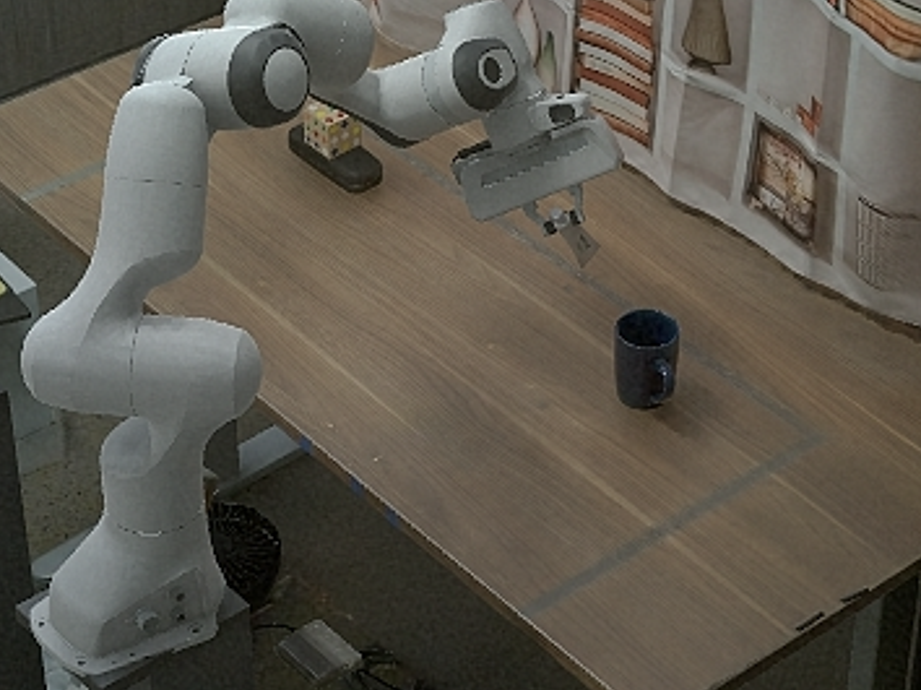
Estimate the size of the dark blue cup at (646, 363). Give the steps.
Physical span ~ 12.5 cm
Edges: (646, 309), (646, 411)
Span in the image = 411 - 309 = 102 px
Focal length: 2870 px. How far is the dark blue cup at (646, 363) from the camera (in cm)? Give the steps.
Distance from the camera = focal length * physical span / span in the image = 2870 * 12.5 / 102 = 351.7 cm
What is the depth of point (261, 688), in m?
4.381
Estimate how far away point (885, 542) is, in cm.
336.8
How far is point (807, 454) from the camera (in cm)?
349.1
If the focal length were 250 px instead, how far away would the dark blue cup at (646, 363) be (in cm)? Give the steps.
Distance from the camera = focal length * physical span / span in the image = 250 * 12.5 / 102 = 30.6 cm
